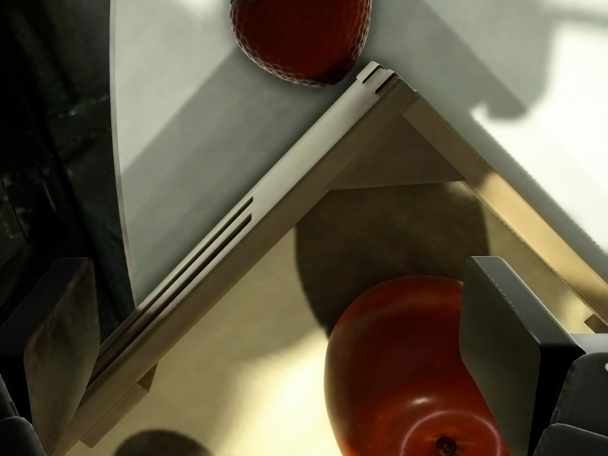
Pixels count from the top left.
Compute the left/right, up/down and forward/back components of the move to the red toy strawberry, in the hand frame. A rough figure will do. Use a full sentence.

I'd say 2 centimetres to the right, 5 centimetres up and 7 centimetres forward.

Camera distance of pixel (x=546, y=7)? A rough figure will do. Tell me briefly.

23 centimetres from the camera.

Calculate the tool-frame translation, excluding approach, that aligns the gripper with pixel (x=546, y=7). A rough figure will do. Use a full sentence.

It's 10 centimetres to the right and 6 centimetres up in the gripper's frame.

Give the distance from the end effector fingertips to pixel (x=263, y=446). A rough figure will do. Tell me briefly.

The gap is 17 centimetres.

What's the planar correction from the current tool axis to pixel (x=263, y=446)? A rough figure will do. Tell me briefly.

Shift 1 centimetre to the left and 13 centimetres down.

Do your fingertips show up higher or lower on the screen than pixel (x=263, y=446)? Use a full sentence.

The fingertips are higher in the image.

